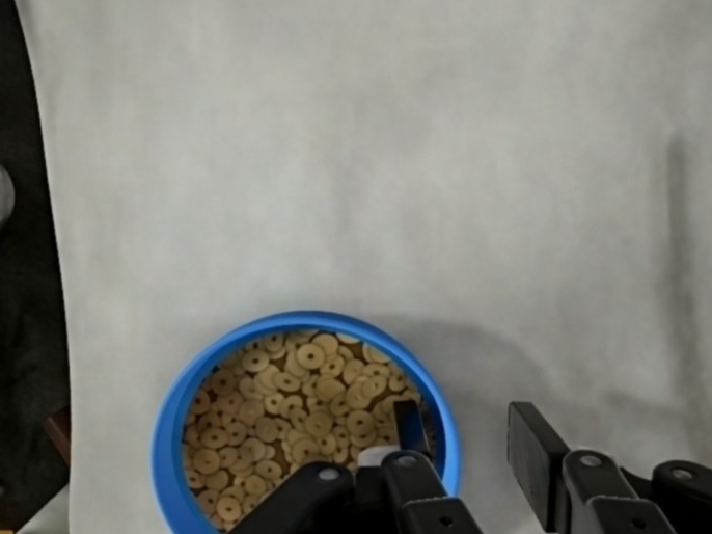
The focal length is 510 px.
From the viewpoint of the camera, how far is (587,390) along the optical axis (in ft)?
0.651

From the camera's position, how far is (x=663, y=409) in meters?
0.194

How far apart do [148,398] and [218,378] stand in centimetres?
5.0

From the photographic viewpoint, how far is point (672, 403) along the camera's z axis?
19.3cm

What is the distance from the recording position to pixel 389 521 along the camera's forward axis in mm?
114

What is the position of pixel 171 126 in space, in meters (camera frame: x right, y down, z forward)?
(-0.066, -0.050, 0.184)

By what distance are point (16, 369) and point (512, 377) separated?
104.4cm

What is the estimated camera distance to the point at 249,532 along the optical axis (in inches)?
3.70

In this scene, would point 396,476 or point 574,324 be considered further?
point 574,324

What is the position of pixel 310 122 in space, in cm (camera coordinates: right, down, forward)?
(-1.6, -5.2, 18.5)

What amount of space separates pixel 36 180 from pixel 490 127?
0.955 m

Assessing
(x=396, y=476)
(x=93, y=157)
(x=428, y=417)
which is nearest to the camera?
(x=396, y=476)

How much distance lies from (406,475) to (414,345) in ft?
0.288

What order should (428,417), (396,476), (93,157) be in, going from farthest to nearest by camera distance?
(93,157) > (428,417) > (396,476)

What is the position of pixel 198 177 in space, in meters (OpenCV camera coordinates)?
(-0.057, -0.032, 0.186)

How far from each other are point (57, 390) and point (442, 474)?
1002mm

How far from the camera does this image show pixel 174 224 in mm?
189

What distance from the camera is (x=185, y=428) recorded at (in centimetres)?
17.1

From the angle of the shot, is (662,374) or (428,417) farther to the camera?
(662,374)

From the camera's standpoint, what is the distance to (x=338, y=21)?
0.596ft

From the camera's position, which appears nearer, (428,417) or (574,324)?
(428,417)

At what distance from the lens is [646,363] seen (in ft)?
0.633

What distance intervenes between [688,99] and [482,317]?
0.352 feet
